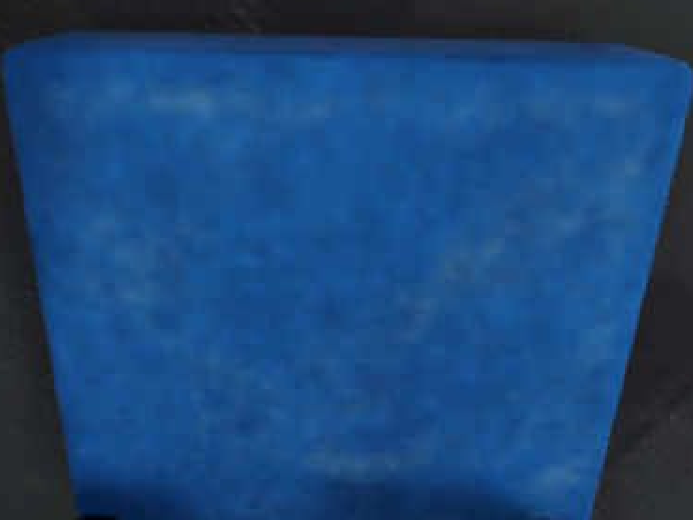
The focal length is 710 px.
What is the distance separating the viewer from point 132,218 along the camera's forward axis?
0.080 meters

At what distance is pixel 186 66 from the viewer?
7.4 cm

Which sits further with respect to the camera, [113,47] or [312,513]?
[312,513]

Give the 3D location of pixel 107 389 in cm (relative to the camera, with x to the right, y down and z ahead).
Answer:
(-3.0, 1.6, 8.8)

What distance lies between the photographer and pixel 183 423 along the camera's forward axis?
0.090m

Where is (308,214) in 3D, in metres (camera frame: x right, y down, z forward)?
(-0.004, -0.005, 0.080)

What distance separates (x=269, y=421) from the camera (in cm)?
9.0

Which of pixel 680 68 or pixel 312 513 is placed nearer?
pixel 680 68

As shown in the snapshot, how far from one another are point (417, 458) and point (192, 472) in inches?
1.19

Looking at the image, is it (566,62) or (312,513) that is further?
(312,513)

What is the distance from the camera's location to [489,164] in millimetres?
78

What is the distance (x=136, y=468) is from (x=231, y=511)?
14mm

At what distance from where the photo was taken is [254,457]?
9.3cm

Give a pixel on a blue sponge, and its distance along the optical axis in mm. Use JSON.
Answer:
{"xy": [288, 276], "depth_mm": 83}

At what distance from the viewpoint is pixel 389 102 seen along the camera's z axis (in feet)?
0.248

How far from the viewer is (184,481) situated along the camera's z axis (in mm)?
94
